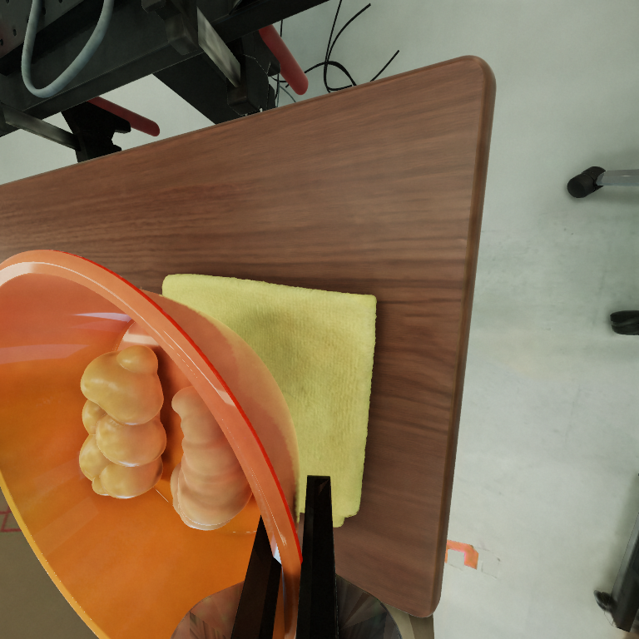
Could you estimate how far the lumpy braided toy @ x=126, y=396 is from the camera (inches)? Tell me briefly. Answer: Estimated at 3.8 inches.
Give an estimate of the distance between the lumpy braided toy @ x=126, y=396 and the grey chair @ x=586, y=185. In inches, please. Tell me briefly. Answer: Approximately 39.3 inches.
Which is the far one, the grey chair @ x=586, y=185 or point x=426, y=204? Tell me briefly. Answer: It's the grey chair @ x=586, y=185.
